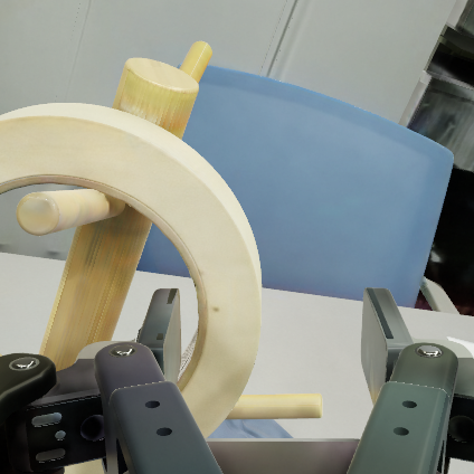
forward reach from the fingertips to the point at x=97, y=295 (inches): 1.8
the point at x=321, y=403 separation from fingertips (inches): 3.2
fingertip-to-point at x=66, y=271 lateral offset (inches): 2.6 left
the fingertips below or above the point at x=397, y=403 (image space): above
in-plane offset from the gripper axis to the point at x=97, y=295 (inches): 2.2 left, 0.4 down
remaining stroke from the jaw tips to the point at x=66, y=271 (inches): 2.0
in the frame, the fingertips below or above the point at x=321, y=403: above
